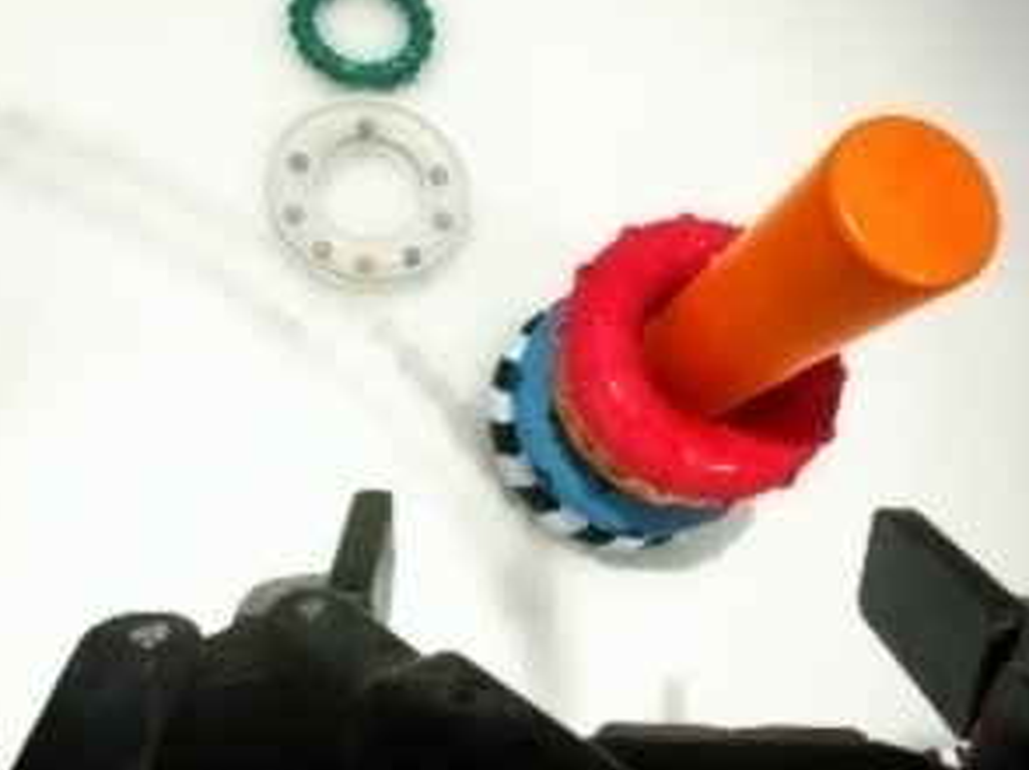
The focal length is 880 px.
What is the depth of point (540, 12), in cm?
41.2
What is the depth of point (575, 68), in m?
0.408
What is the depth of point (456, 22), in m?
0.401
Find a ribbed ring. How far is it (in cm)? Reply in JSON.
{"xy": [775, 456], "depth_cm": 26.0}
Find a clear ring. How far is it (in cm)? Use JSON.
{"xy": [299, 169], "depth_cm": 34.0}
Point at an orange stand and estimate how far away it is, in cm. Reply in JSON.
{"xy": [771, 295], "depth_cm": 20.4}
